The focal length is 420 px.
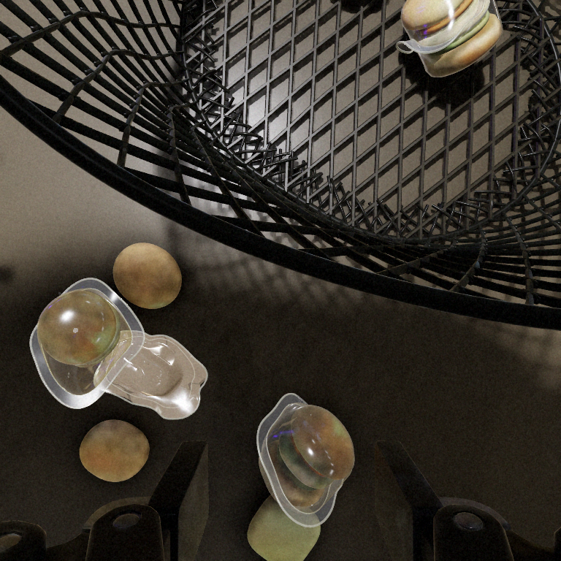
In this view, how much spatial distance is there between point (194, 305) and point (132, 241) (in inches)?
1.36

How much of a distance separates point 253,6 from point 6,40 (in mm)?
97

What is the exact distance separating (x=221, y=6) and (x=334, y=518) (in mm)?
199

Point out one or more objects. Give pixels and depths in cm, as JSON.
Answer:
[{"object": "bun", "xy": [124, 446], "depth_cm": 15.2}, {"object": "black wire basket", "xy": [315, 263], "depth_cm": 6.0}]

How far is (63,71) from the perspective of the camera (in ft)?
0.25

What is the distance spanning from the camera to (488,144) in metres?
0.16

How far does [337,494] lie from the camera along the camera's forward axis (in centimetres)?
16.1

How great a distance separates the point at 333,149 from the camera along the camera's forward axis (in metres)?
0.16

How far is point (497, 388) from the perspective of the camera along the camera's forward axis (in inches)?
6.31

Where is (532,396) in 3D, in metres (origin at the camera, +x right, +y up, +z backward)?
(0.095, -0.044, -0.160)

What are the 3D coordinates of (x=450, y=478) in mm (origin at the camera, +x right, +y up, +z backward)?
(64, -75, -160)

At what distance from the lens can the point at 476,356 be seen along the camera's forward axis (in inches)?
6.32

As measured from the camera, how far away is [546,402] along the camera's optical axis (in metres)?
0.16

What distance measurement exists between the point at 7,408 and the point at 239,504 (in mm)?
97

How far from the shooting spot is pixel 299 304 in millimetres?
162
